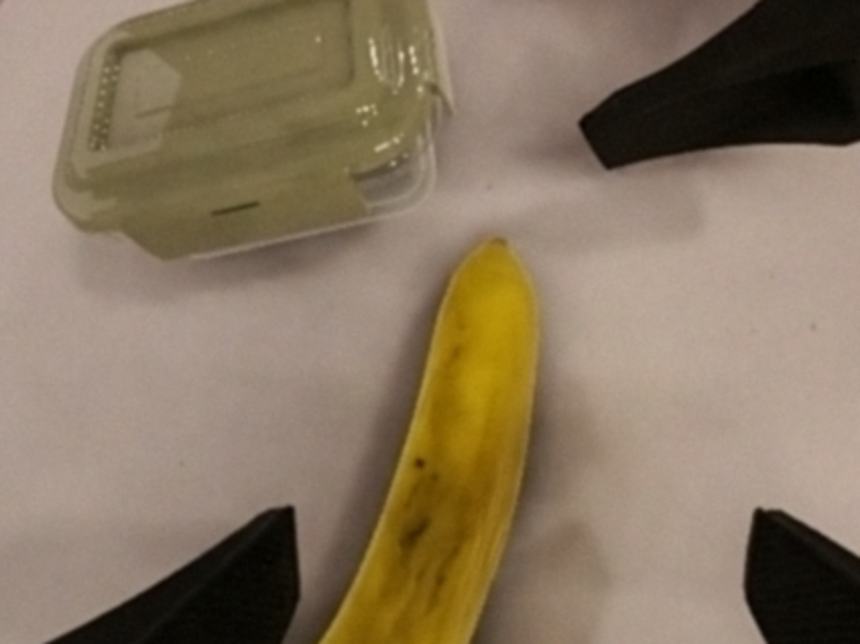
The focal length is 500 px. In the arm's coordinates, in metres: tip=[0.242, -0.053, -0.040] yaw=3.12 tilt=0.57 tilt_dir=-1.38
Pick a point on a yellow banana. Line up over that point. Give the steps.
Yellow banana: at (432, 606)
Going straight down, the gripper lands at: (536, 529)
Gap right in the picture ≈ -0.025 m
Gap up in the picture ≈ -0.017 m
Picture right, in the arm's axes = (cos(yaw), sin(yaw)) = (cos(3.12), sin(3.12)) = (-1.000, 0.022)
Picture up, in the arm's axes = (-sin(yaw), cos(yaw)) = (-0.022, -1.000)
Move = gap right × picture right + gap up × picture up = -0.025 × (-1.000, 0.022) + (-0.017) × (-0.022, -1.000) = (0.025, 0.016) m
Goal = tip + move = (0.242, -0.053) + (0.025, 0.016) = (0.267, -0.037) m
Length of the move = √(0.025² + 0.016²) = 0.030 m
Lined up already (within 0.02 m)? 0.030 ≥ 0.02, so no
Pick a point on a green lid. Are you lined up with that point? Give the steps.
Green lid: at (344, 33)
Going straight down, the gripper lands at: (536, 529)
Gap right in the picture ≈ -0.057 m
Gap up in the picture ≈ 0.160 m
Picture right, in the arm's axes = (cos(yaw), sin(yaw)) = (cos(3.12), sin(3.12)) = (-1.000, 0.022)
Picture up, in the arm's axes = (-sin(yaw), cos(yaw)) = (-0.022, -1.000)
Move = gap right × picture right + gap up × picture up = -0.057 × (-1.000, 0.022) + 0.160 × (-0.022, -1.000) = (0.053, -0.161) m
Goal = tip + move = (0.242, -0.053) + (0.053, -0.161) = (0.295, -0.214) m
Length of the move = √(0.053² + (-0.161)²) = 0.169 m
Lined up (within 0.02 m)? 0.169 ≥ 0.02, so no
